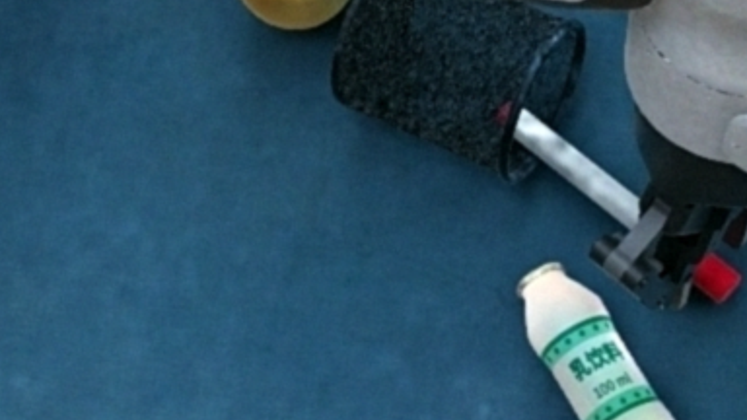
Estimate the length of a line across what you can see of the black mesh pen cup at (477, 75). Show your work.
Real size: about 12.3 cm
Endpoints: (342, 25), (565, 109)
Size in the image = sqrt((565 - 342)^2 + (109 - 25)^2) = 238 px
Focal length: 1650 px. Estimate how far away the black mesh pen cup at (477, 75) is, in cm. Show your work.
Depth = focal length * real size / size in the image = 1650 * 12.3 / 238 = 85.3 cm
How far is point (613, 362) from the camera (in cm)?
75.1
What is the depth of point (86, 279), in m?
0.844
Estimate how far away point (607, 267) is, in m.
0.666
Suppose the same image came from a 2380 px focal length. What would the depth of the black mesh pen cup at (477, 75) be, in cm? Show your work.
Depth = focal length * real size / size in the image = 2380 * 12.3 / 238 = 123.0 cm
